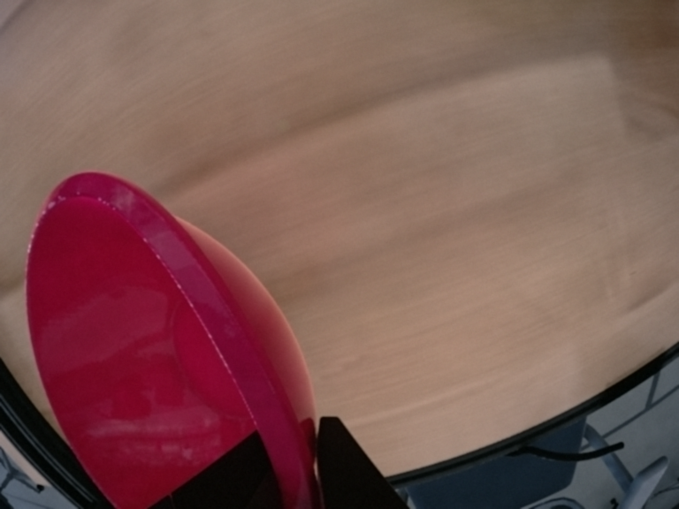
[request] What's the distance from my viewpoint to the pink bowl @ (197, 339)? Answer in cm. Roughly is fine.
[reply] About 11 centimeters from the camera.
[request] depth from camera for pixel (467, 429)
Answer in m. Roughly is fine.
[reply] Roughly 0.17 meters.
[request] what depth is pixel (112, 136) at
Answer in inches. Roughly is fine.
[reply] 5 inches, roughly.
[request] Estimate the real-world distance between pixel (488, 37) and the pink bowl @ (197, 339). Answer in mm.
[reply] roughly 155 millimeters
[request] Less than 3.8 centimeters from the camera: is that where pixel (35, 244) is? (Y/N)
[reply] N
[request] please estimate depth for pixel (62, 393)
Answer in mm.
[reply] It's roughly 91 millimeters from the lens.
